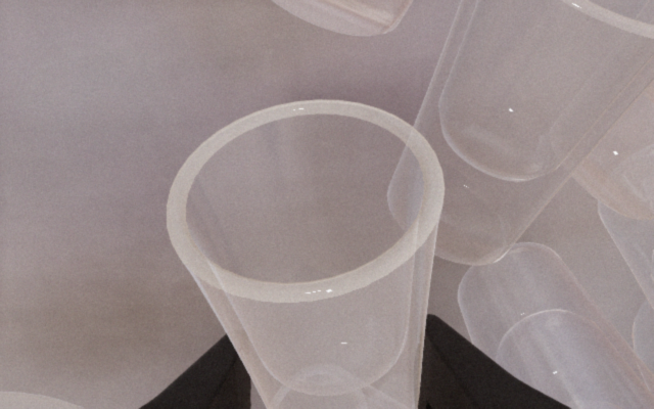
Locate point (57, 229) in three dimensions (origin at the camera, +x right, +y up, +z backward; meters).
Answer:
(-0.050, -0.005, -0.145)

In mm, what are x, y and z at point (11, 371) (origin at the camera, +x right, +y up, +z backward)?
(-66, -35, -165)

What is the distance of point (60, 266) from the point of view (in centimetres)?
15.0

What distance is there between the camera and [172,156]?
139 mm

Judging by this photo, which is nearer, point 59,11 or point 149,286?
point 59,11

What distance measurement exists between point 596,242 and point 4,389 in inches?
5.22

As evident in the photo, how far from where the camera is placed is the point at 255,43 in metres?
0.13

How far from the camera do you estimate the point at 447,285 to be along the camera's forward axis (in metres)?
0.18

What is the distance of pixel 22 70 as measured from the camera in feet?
0.41

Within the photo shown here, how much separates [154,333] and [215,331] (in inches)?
0.50

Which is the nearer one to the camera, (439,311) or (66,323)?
(66,323)

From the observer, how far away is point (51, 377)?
0.17 m

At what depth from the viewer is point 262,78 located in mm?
133

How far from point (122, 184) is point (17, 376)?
0.06 metres

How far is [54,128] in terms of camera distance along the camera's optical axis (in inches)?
5.18

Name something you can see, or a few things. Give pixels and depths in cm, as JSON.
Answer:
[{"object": "small clear glass", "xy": [322, 245], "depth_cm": 12.1}]

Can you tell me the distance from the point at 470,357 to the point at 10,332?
0.329 feet

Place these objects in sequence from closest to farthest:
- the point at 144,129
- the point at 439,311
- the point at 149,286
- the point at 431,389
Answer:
the point at 431,389 < the point at 144,129 < the point at 149,286 < the point at 439,311
